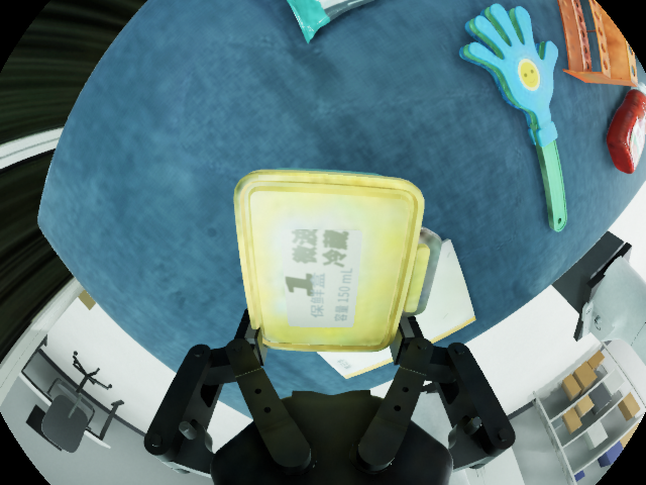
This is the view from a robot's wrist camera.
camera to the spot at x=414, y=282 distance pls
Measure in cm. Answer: 10.8 cm
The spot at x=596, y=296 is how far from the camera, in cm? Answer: 27.5 cm
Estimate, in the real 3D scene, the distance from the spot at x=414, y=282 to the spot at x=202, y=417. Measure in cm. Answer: 11.3 cm
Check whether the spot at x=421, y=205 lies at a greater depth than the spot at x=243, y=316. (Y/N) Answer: N
